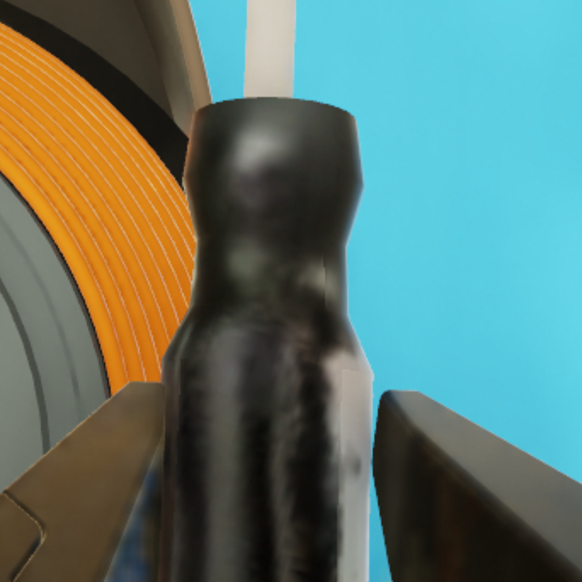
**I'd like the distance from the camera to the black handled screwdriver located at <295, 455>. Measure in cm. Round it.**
11

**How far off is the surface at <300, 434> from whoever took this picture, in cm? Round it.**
11

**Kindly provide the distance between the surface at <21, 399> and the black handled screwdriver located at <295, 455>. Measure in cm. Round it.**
7

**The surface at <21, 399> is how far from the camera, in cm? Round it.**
15

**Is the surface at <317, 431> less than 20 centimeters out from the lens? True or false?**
True.

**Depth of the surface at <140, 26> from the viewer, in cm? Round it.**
26

